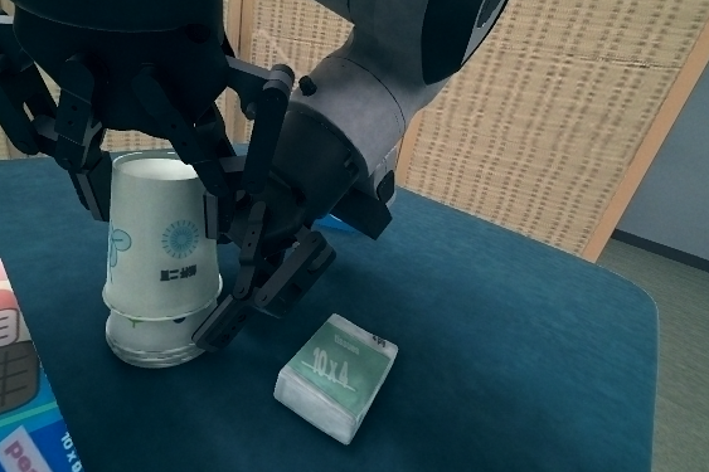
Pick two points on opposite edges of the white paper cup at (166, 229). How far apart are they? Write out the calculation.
Real size ≈ 10.5 cm
Edge pixels: (160, 320), (173, 152)
Apparent size = √((173 − 160)² + (320 − 152)²) = 169 px
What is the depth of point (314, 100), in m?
0.255
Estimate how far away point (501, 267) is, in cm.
44.8
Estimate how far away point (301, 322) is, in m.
0.298
